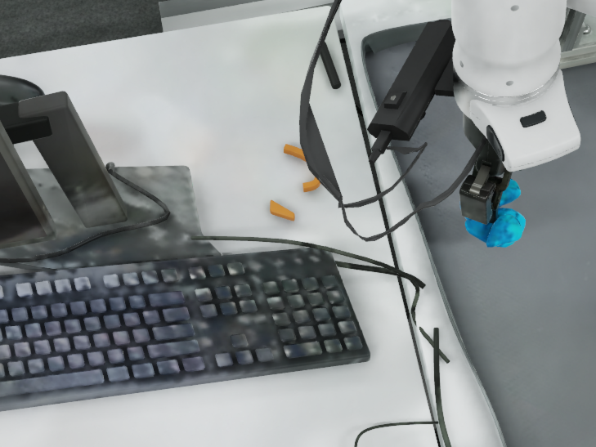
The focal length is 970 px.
Report the depth value at the monitor cable @ [111, 164]. Tell me briefly.
The depth is 1.061 metres.
Report the depth value at pixel [395, 104]. Tell me briefly.
The depth is 0.877 metres.
Report the depth value at pixel [62, 430]. Tell me briefly.
The depth is 1.008 metres.
Report the depth value at the black keyboard @ [100, 346]. Tell me briefly.
The depth is 1.022 metres.
Report the depth value at pixel [153, 120]. Tell me briefly.
The depth is 1.182 metres.
Report the depth value at pixel [241, 76]. Tell me briefly.
The depth is 1.209 metres.
